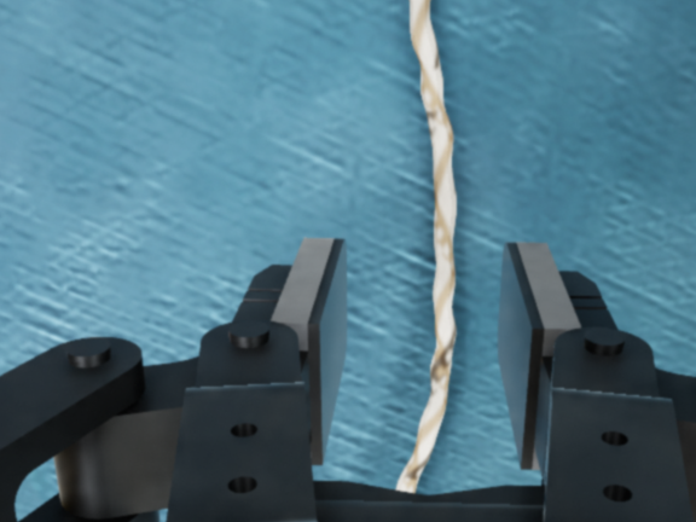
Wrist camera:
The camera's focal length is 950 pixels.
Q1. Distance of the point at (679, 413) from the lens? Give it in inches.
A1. 4.3 inches

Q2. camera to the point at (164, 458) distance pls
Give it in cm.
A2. 11.5 centimeters

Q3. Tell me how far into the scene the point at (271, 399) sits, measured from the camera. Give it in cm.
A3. 9.5 centimeters

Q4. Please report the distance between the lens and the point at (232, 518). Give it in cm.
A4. 7.6 centimeters

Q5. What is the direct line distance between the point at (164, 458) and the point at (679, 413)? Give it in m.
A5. 0.062 meters

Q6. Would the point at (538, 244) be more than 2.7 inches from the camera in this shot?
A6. yes

